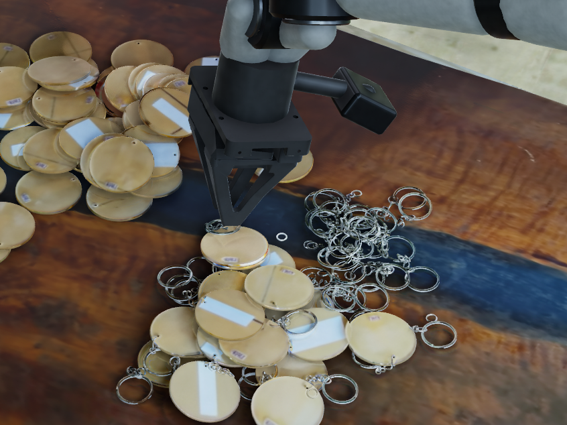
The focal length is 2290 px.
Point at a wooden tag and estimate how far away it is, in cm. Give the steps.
Location: (122, 163)
Edge pixels: (89, 164), (154, 164)
Apparent span = 154 - 89 = 65 px
True span ≈ 5.0 cm
Distance = focal length · true span / apparent span = 2290 · 5.0 / 65 = 176.2 cm
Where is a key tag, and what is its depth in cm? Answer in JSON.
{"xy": [334, 340], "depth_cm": 165.0}
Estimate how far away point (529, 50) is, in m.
3.107
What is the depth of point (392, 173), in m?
1.798
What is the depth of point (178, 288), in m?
1.693
